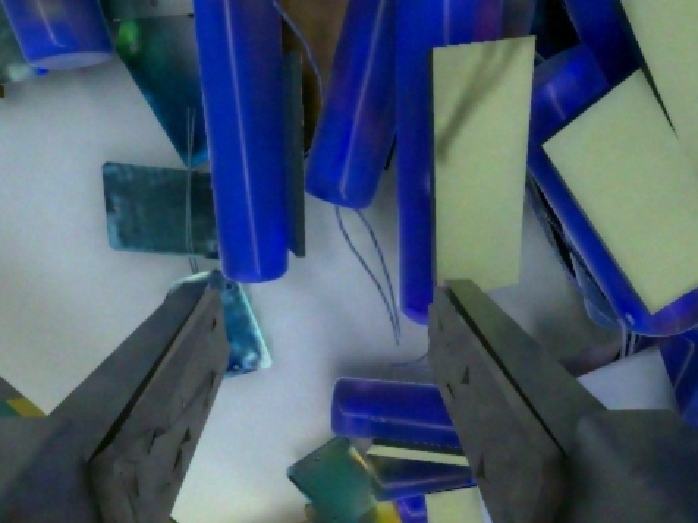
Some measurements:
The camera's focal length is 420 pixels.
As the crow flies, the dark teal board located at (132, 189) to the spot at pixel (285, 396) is 8.1 cm.
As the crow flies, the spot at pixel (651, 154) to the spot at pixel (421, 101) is 4.2 cm.
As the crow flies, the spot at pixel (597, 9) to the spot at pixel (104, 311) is 14.1 cm.
